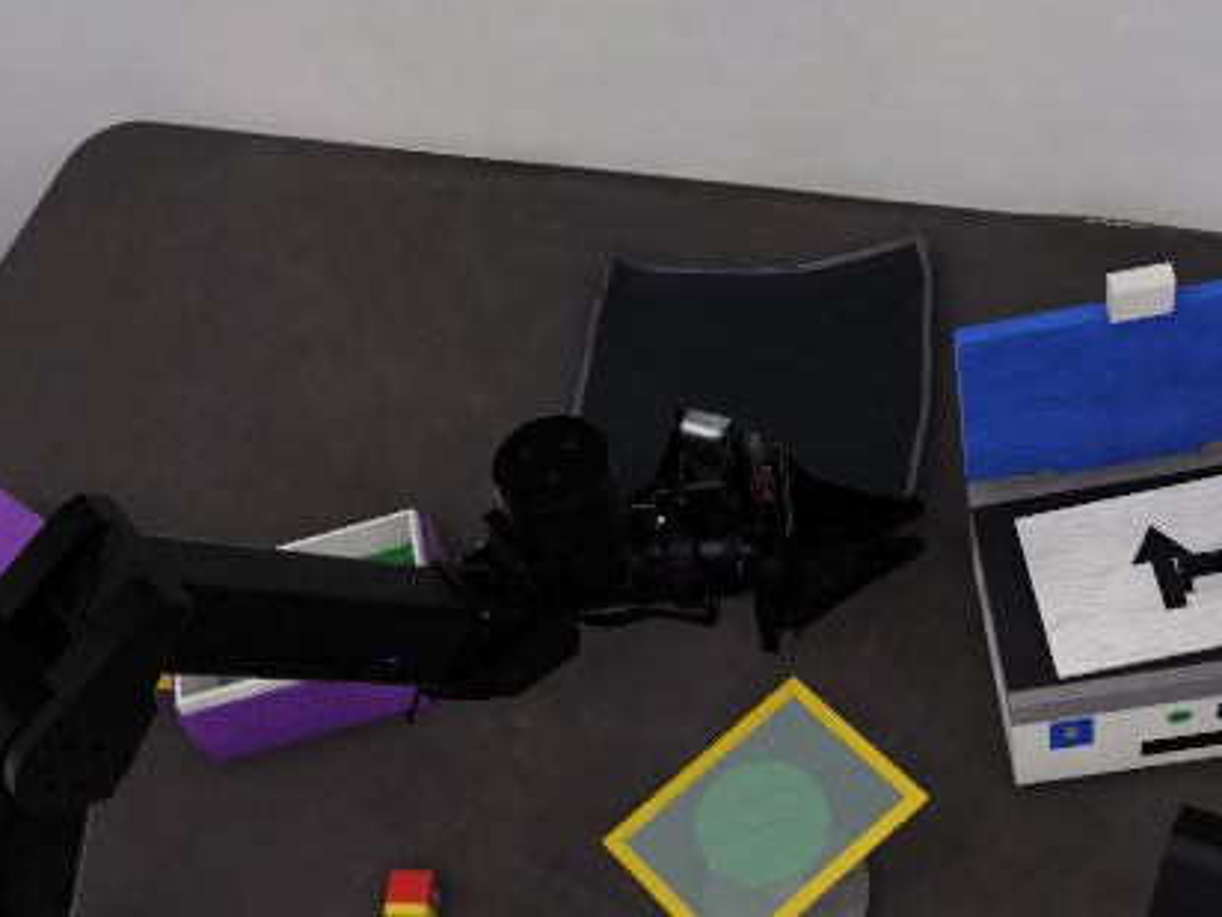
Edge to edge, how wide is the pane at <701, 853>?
13.9 cm

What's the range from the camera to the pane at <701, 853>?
94.5 cm

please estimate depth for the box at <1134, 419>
97.4 cm

